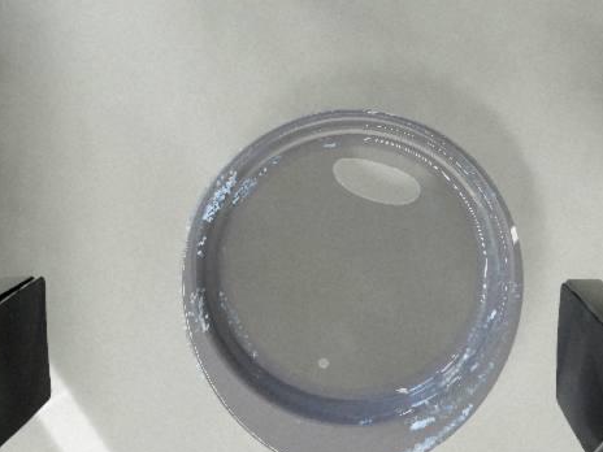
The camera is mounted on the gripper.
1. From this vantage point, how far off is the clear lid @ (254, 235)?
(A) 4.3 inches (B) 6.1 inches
B
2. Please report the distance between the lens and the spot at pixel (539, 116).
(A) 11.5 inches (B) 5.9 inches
B
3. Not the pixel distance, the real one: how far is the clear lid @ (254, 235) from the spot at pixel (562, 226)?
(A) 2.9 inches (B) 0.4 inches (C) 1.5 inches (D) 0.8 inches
A
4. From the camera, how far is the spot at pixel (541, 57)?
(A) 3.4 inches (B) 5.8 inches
B
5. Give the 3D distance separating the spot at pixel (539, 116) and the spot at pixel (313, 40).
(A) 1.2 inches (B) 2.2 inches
B
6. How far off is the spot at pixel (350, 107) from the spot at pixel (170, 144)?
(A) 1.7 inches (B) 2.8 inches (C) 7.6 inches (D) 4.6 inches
A
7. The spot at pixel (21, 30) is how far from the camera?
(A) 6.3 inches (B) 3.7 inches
A
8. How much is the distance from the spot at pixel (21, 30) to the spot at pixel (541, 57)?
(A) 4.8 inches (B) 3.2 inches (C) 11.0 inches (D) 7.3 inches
A
